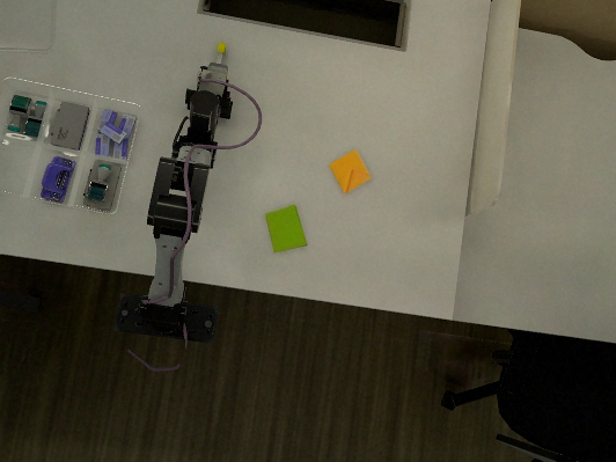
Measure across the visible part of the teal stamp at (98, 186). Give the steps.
True size ~ 8.1 cm
Edges: (95, 200), (105, 164)
Apparent size = sqrt((105 - 95)**2 + (200 - 164)**2) = 37 px
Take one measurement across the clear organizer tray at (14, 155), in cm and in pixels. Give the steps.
True size ~ 25.3 cm
Edges: (49, 204), (73, 90)
Apparent size = sqrt((73 - 49)**2 + (204 - 90)**2) = 116 px
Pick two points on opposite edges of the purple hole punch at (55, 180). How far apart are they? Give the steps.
True size ~ 9.7 cm
Edges: (49, 200), (63, 157)
Apparent size = sqrt((63 - 49)**2 + (200 - 157)**2) = 45 px
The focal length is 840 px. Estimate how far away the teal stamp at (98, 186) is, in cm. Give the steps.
Depth = focal length * true size / apparent size = 840 * 8.1 / 37 = 183.9 cm
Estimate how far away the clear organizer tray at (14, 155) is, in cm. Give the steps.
Depth = focal length * true size / apparent size = 840 * 25.3 / 116 = 183.2 cm
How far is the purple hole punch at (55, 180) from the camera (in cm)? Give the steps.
Depth = focal length * true size / apparent size = 840 * 9.7 / 45 = 181.1 cm
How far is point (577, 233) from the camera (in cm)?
215.4
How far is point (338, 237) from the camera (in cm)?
190.4
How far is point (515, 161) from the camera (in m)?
2.160
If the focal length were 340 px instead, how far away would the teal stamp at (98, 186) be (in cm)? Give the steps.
Depth = focal length * true size / apparent size = 340 * 8.1 / 37 = 74.4 cm
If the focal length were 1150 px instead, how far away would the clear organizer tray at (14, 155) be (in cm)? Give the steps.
Depth = focal length * true size / apparent size = 1150 * 25.3 / 116 = 250.8 cm
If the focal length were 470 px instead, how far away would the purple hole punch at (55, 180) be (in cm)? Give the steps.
Depth = focal length * true size / apparent size = 470 * 9.7 / 45 = 101.3 cm
